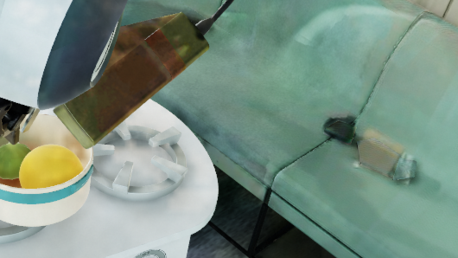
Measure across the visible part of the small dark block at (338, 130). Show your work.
Real size ≈ 9.5 cm
Endpoints: (328, 126), (353, 136)
Size in the image = √((353 − 328)² + (136 − 126)²) = 27 px
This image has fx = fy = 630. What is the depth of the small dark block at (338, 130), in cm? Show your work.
Depth = focal length × real size ÷ size in the image = 630 × 9.5 ÷ 27 = 221.7 cm
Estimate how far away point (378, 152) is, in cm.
223.0
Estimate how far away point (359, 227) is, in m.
1.96
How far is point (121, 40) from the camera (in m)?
0.47
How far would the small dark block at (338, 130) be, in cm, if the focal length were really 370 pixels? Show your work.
Depth = focal length × real size ÷ size in the image = 370 × 9.5 ÷ 27 = 130.2 cm
